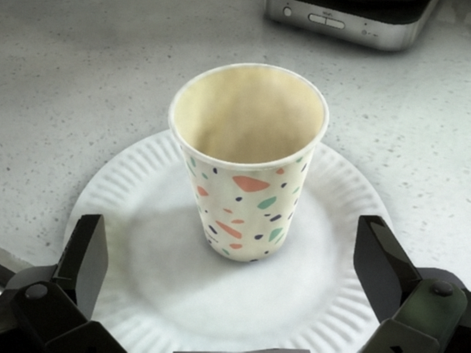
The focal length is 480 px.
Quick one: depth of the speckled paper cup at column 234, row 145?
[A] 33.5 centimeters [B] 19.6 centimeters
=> A
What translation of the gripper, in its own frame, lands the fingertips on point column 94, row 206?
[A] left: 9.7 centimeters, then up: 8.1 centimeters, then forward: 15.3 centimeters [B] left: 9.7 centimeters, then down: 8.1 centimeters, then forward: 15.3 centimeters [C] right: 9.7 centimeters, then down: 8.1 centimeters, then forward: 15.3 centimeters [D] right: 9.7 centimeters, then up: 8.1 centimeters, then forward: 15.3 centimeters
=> B
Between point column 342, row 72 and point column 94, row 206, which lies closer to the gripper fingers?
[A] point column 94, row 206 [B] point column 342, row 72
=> A
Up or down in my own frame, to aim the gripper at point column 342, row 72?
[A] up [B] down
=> B
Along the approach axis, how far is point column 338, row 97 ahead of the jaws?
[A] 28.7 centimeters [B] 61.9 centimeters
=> A
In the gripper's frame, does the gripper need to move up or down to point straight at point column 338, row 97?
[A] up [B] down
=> B
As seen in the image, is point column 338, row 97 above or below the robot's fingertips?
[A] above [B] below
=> A
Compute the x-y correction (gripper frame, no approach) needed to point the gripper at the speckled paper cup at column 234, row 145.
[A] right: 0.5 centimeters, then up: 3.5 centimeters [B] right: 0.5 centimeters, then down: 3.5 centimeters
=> B
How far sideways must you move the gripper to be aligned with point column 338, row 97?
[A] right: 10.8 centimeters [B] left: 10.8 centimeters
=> A
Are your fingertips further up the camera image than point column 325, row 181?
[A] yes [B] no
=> B
